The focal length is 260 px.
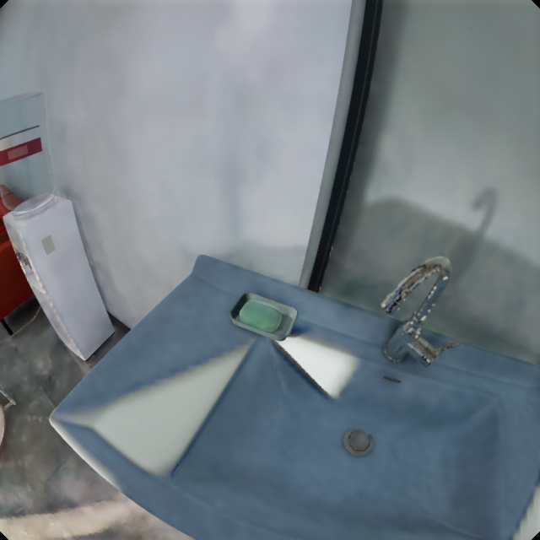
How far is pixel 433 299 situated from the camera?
1.218ft

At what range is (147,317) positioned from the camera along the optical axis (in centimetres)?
48.4

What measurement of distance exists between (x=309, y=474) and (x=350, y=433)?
0.135m

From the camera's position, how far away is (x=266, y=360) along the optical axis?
508mm

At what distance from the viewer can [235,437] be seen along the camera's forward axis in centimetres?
39.3

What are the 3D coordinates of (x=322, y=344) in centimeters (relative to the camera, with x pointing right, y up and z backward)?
(10.6, -15.0, -49.9)

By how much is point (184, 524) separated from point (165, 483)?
0.226ft

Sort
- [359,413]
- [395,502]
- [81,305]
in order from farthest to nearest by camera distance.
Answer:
[81,305], [359,413], [395,502]

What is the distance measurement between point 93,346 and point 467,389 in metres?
1.609

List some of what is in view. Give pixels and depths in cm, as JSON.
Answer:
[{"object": "white water dispenser", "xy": [70, 278], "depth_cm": 93.8}, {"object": "chrome tap lever", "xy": [424, 359], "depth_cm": 40.3}]

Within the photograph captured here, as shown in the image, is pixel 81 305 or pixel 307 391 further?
pixel 81 305

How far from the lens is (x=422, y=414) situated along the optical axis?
1.467 ft

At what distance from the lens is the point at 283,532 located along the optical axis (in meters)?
0.219

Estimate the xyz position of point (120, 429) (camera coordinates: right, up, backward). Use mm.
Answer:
(-236, -250, -306)

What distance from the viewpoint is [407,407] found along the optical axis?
456mm

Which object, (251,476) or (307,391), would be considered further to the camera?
(307,391)

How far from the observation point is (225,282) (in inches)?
23.59

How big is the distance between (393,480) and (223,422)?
14.98 inches
